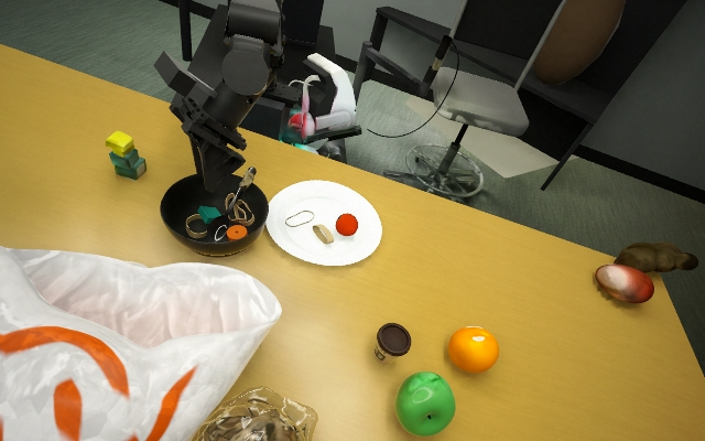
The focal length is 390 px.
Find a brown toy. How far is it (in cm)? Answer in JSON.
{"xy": [638, 253], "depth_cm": 86.3}
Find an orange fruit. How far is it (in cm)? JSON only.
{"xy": [472, 343], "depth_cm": 59.5}
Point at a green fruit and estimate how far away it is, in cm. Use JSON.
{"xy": [416, 400], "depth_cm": 49.8}
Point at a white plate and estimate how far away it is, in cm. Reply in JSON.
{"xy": [357, 246], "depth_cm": 74.7}
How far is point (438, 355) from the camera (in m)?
0.632
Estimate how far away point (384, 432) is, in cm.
53.1
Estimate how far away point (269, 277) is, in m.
0.661
